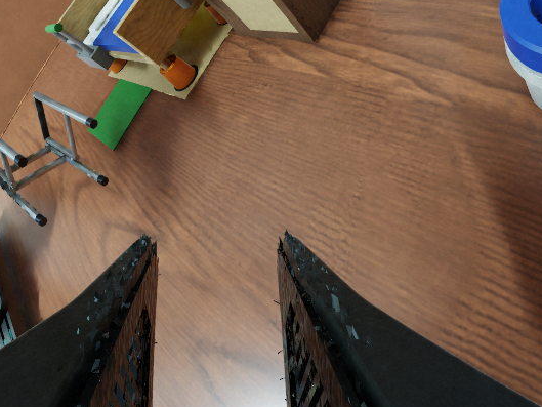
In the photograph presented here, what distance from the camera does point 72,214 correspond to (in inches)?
17.35

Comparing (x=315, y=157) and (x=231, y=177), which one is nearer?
(x=315, y=157)

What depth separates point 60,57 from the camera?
78.5cm

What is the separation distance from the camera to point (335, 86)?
11.04 inches

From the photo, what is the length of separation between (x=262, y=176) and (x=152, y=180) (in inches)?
5.32

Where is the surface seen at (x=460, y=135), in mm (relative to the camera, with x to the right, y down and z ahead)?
(115, -37, 212)

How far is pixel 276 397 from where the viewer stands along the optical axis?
0.218 m

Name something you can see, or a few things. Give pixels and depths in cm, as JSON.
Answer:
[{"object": "thick blue ring", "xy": [537, 47], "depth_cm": 13.3}]

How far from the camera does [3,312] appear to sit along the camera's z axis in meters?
0.384

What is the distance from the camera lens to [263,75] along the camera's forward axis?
1.087 ft

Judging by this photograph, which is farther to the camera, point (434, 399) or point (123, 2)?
point (123, 2)

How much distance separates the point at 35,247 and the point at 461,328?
51.8cm

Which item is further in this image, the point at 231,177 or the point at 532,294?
the point at 231,177

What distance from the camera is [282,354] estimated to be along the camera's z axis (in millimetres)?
228

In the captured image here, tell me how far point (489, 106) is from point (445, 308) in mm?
120

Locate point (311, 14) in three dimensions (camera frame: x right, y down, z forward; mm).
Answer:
(37, -154, 292)

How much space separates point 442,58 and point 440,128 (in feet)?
0.179

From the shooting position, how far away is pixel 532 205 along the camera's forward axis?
175mm
